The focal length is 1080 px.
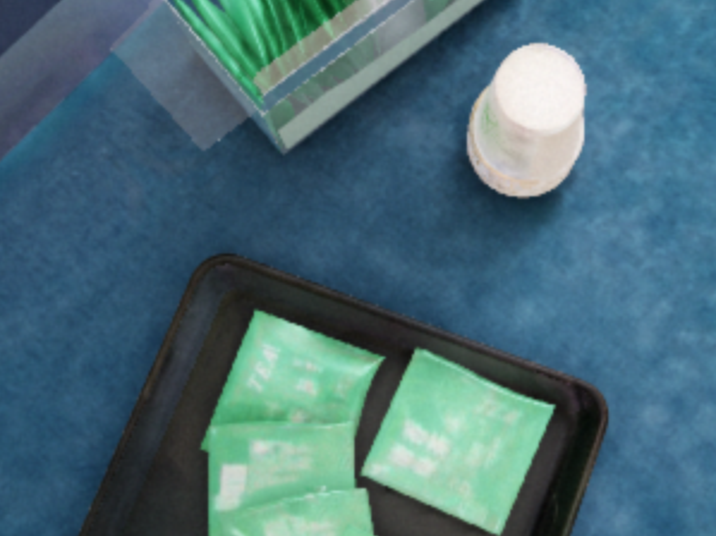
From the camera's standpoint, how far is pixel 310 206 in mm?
724

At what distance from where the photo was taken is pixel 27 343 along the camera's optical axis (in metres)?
0.722

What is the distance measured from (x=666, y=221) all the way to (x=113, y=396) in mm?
376

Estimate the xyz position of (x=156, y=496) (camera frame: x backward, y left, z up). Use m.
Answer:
(-0.698, 0.123, -0.142)

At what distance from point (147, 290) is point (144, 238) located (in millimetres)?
35

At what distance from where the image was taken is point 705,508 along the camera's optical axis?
26.59 inches

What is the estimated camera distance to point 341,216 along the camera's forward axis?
722 millimetres

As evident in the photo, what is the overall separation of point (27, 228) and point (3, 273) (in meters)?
0.032

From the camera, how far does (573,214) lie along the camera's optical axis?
71.2cm

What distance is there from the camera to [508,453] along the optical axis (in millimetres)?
682

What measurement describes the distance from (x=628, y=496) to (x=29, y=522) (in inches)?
14.72

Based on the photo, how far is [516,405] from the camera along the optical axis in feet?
2.248

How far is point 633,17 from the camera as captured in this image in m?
0.731

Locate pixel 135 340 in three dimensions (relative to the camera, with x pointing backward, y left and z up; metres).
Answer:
(-0.717, 0.140, -0.047)
